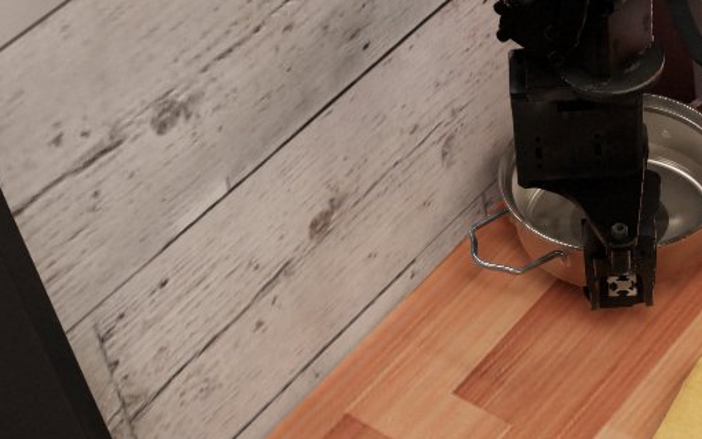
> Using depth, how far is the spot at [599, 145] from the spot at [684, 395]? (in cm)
About 10.3 centimeters.
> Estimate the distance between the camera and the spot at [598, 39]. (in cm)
About 54.5 centimeters.
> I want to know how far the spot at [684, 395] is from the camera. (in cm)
About 60.6 centimeters.
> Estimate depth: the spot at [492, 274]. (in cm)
About 68.1 centimeters.
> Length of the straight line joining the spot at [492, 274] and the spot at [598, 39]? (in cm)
About 16.2 centimeters.
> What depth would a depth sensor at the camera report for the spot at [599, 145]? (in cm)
About 58.1 centimeters.
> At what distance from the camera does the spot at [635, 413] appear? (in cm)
About 61.6 centimeters.
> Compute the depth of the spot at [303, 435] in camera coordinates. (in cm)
About 63.4 centimeters.
